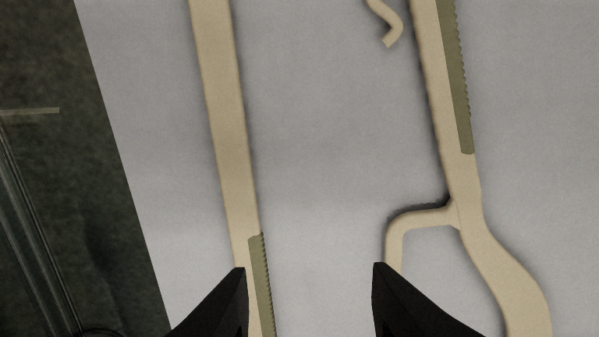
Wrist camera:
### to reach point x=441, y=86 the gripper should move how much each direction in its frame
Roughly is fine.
4 cm right, then 4 cm up, then 4 cm forward

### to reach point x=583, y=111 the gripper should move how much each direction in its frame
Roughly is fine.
9 cm right, then 3 cm up, then 5 cm forward

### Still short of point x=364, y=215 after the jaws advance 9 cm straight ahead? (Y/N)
N

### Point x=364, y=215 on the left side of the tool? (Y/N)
N

